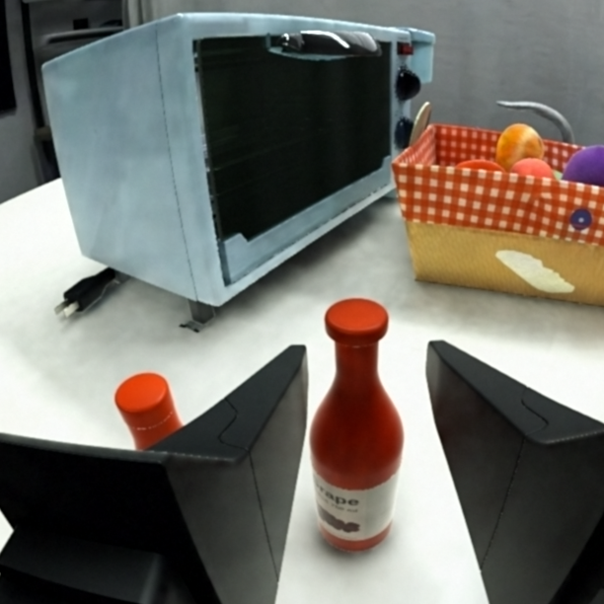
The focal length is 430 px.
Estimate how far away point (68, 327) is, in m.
0.297
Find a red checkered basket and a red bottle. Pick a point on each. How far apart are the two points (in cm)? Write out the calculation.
Red checkered basket: pixel (450, 239), depth ≈ 30.3 cm
Red bottle: pixel (365, 479), depth ≈ 12.4 cm
Offset across the image ≈ 12.4 cm
Depth offset = 30.3 − 12.4 = 17.9 cm
Straight-line distance = √(offset across the image² + depth offset²) = √(12.4² + 17.9²) = 21.8 cm
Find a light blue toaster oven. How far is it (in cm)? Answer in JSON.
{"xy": [318, 113], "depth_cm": 30.0}
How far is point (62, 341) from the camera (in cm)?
28.1
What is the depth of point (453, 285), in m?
0.333
